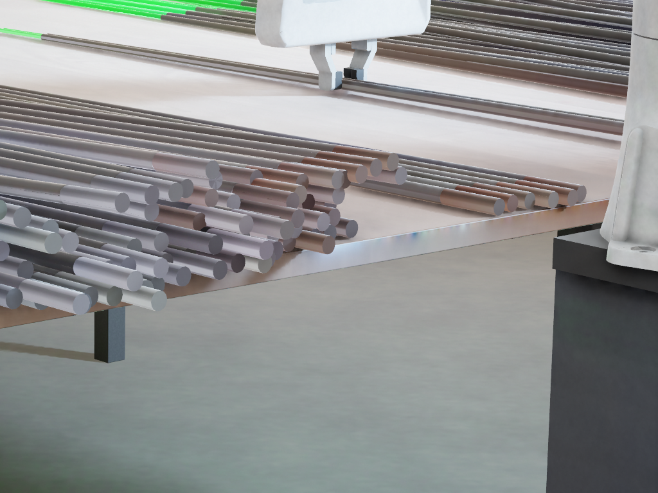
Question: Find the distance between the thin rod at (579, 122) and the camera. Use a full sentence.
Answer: From the viewpoint of this photo, the thin rod at (579, 122) is 7.1 ft away.

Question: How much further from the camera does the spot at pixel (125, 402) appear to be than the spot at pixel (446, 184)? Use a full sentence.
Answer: The front-to-back separation from the spot at pixel (446, 184) back to the spot at pixel (125, 402) is 8.0 ft.

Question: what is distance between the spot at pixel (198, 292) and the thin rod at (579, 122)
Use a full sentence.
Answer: The Euclidean distance from the spot at pixel (198, 292) to the thin rod at (579, 122) measures 2.1 ft.

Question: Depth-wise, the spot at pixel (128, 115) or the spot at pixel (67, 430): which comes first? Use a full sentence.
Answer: Checking the spot at pixel (128, 115) against the spot at pixel (67, 430), the one with less depth is the spot at pixel (128, 115).

